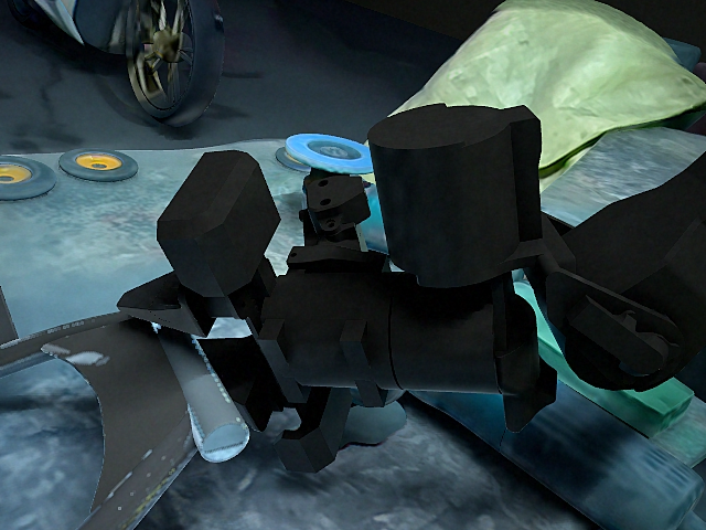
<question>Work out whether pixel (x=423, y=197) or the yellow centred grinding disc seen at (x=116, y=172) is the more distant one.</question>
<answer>yellow centred grinding disc seen at (x=116, y=172)</answer>
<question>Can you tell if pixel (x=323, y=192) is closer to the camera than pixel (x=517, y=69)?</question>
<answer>Yes.</answer>
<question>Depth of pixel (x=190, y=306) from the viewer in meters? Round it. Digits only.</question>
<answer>0.31</answer>
